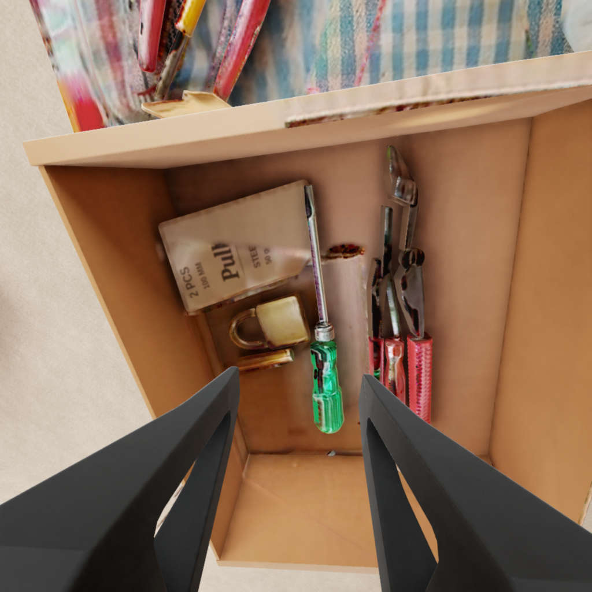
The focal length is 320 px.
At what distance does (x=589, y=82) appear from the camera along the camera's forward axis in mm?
92

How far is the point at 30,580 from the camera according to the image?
0.036 m

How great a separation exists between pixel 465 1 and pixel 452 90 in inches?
4.17

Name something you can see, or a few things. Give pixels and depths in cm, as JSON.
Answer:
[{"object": "brass padlock", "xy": [284, 314], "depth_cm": 21.8}, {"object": "brass cylinder", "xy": [282, 355], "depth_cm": 23.6}, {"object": "red screwdriver", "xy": [393, 359], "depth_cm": 22.4}, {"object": "red handled pliers", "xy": [239, 52], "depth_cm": 16.1}]

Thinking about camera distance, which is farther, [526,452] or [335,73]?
[526,452]

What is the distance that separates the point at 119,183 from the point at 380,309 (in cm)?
16.4

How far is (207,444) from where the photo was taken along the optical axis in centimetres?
9.8

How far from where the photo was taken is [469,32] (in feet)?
0.526

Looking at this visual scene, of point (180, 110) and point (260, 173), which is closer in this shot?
point (180, 110)

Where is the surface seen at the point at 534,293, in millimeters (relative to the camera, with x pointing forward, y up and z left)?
(186, 2, -138)

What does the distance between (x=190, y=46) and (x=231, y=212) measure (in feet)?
0.294

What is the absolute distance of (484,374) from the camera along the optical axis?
0.238 meters

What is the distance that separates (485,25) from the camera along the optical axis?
0.158 m

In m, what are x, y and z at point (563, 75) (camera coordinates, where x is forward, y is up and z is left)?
(0.092, 0.064, -0.077)

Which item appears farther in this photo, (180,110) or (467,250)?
(467,250)

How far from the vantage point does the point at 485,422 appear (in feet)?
0.843

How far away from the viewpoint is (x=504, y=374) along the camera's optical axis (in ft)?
0.752

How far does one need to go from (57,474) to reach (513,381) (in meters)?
0.254
